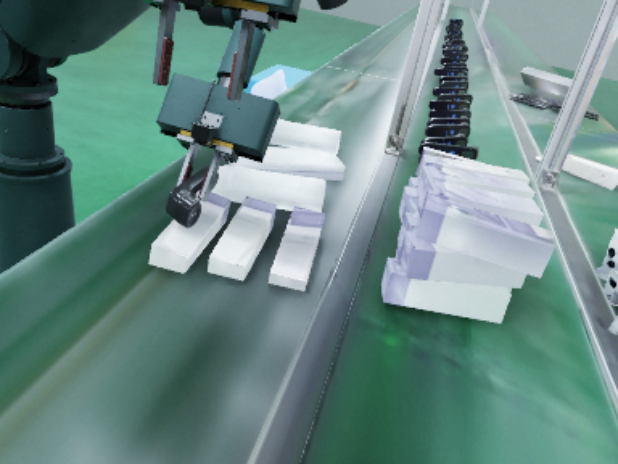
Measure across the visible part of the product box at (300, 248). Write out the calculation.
True span: about 5.1 cm
Edge pixels: (280, 243), (315, 253)
Span in the image = sqrt((315 - 280)^2 + (253 - 243)^2) = 36 px
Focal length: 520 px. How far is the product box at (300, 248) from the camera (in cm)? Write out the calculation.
Depth = focal length * true span / span in the image = 520 * 5.1 / 36 = 73.7 cm
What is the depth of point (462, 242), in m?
0.66
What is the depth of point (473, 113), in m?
1.77
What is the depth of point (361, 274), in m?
0.75
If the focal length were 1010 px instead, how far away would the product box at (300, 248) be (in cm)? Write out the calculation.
Depth = focal length * true span / span in the image = 1010 * 5.1 / 36 = 143.1 cm
